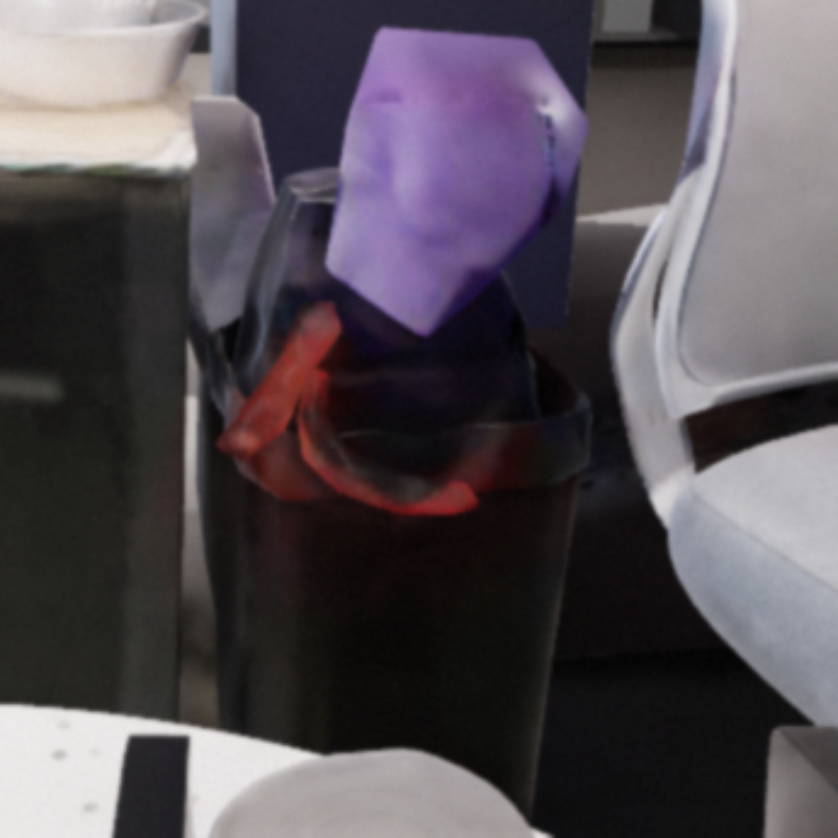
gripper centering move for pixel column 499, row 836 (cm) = 0.6 to the right; 1.5 down
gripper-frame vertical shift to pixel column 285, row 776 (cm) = 1.3 down
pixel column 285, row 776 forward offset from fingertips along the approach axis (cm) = 2.6
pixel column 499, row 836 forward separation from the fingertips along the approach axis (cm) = 1.4
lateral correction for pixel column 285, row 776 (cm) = 2.0 to the left
